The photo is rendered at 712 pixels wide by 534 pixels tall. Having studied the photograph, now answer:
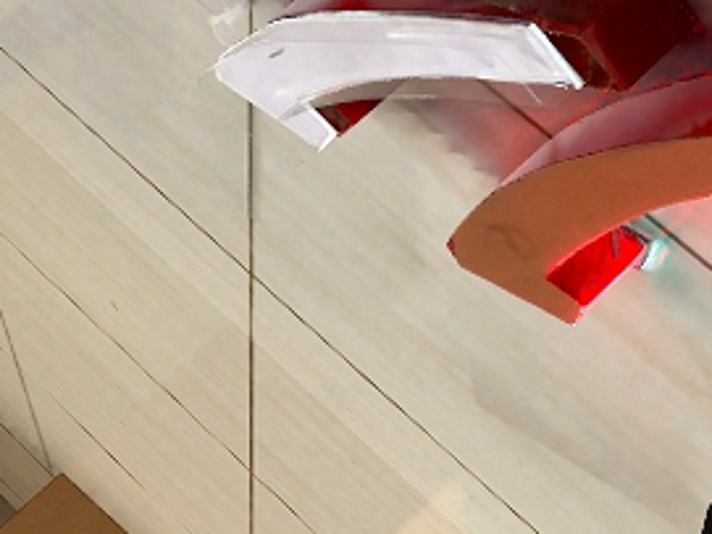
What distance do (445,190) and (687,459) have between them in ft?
0.594

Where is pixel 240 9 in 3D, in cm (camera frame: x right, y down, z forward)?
(-6.1, -13.4, 88.0)

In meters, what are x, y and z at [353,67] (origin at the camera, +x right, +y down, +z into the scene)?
(-0.001, -0.086, 0.729)

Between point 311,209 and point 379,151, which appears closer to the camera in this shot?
point 379,151

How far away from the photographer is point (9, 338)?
6.196ft

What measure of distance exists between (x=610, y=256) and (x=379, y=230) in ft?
0.748

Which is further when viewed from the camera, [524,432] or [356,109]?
[524,432]

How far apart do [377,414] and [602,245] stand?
434mm

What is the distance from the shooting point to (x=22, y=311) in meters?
1.746

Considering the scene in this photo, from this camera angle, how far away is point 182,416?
1543mm

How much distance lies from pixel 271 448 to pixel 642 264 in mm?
692

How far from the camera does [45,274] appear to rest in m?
1.565

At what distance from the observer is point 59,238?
1.443 m

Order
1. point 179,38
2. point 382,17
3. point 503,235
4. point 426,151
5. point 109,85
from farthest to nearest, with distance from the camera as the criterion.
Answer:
point 109,85 → point 179,38 → point 426,151 → point 503,235 → point 382,17

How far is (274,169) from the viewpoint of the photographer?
3.247 feet

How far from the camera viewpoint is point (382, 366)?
1076 millimetres

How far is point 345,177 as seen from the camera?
0.924 m
